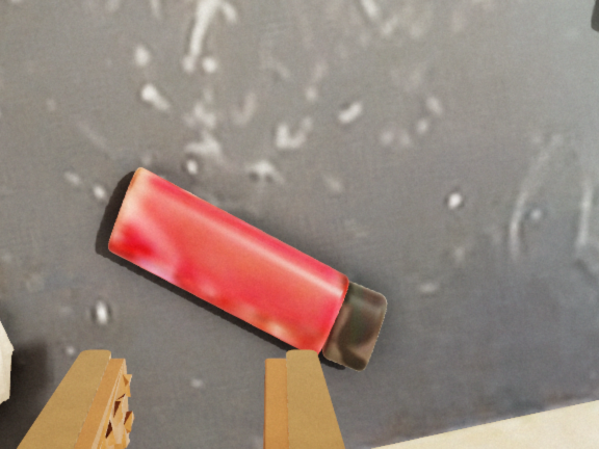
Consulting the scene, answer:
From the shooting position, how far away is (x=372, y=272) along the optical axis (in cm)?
24.6

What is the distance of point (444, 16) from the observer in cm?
22.8

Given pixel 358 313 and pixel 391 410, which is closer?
pixel 358 313

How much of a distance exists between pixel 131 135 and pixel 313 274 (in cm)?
6.2

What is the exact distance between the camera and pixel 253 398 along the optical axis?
0.255 meters

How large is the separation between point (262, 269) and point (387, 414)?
6.1cm

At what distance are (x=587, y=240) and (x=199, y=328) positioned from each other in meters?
0.111

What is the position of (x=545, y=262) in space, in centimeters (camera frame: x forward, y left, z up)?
(24.4, -6.8, -1.0)

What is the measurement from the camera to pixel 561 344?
0.822ft

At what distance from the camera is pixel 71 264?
9.67 inches

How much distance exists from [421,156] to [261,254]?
5.1cm

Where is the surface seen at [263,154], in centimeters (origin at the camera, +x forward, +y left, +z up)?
(23.7, 1.0, 1.9)

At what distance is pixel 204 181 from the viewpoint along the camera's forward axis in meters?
0.239

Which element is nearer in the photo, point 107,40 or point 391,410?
point 107,40

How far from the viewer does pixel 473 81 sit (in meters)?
0.232

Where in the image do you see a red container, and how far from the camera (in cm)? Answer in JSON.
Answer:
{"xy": [265, 272], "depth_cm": 23.2}

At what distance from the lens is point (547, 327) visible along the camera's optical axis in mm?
249
